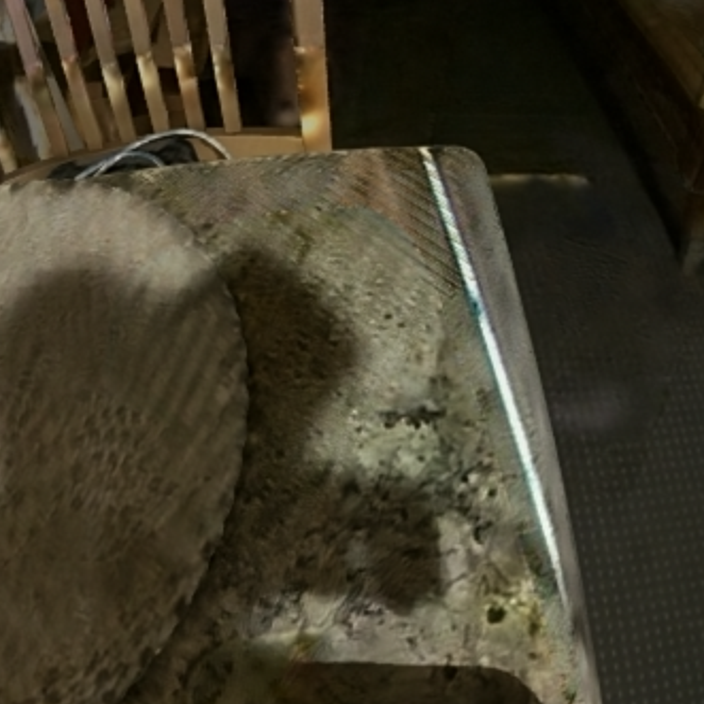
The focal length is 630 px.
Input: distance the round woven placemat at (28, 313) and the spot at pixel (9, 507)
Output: 0.116 m
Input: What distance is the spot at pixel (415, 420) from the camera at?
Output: 0.287 m
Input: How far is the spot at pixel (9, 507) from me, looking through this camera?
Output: 0.264 m
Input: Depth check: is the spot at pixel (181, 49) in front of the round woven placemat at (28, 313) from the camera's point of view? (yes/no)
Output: no
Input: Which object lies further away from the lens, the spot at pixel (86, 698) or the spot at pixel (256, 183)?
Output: the spot at pixel (256, 183)
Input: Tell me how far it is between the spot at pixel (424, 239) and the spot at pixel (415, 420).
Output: 0.114 m
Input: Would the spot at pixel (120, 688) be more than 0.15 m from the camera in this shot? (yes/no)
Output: yes
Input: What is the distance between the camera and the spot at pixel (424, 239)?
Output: 0.350 m
